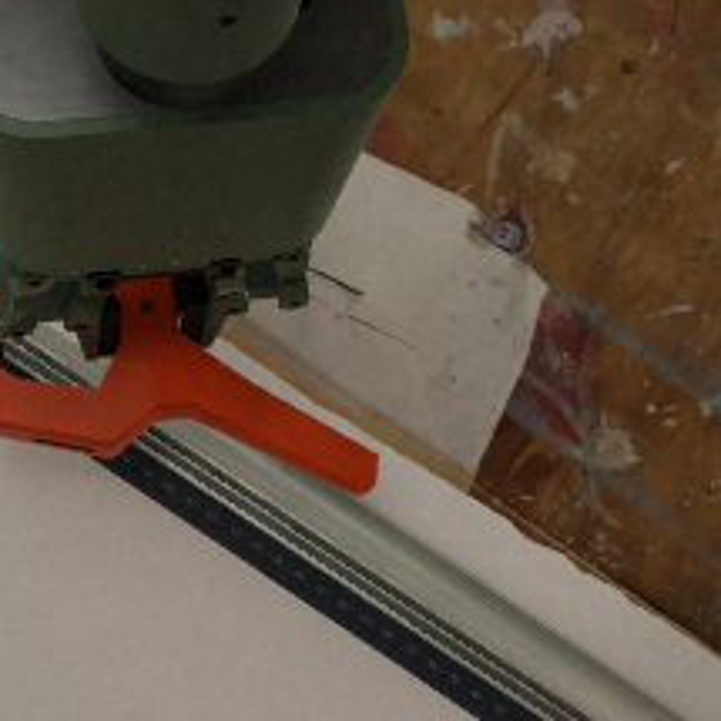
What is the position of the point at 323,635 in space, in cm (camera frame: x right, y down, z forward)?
(-1.4, 10.1, 51.9)

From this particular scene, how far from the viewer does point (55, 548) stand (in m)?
0.509

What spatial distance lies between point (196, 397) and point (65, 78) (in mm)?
195

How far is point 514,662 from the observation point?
0.522m

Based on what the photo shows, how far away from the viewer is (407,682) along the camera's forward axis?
0.521 metres

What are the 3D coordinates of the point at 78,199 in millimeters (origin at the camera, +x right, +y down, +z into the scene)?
(-66, -38, 329)

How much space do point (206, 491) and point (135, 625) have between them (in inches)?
2.16

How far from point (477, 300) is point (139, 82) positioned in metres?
0.299

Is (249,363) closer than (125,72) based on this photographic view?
No

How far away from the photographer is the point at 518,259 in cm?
58.3

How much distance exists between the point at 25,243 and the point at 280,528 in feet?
0.653

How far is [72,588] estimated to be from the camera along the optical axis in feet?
1.662

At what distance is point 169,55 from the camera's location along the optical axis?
269mm

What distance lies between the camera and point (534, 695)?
0.521 meters

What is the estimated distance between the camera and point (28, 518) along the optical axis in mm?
510

